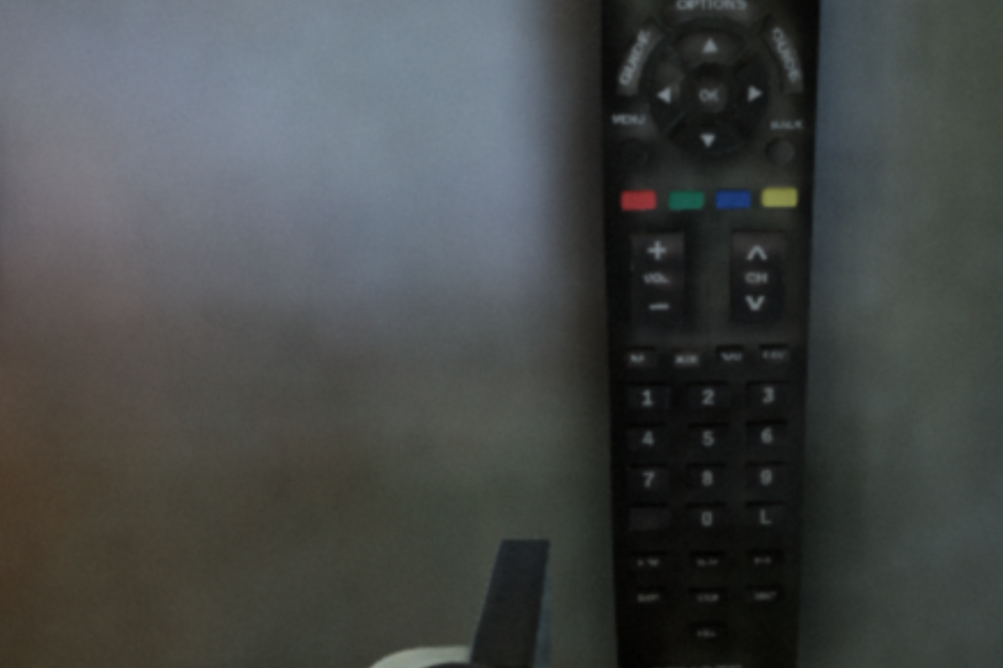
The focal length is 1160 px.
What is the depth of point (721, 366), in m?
0.282
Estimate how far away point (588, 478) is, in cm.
32.0
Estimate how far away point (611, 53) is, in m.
0.256
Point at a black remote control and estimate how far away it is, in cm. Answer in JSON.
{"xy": [712, 56], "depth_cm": 25.6}
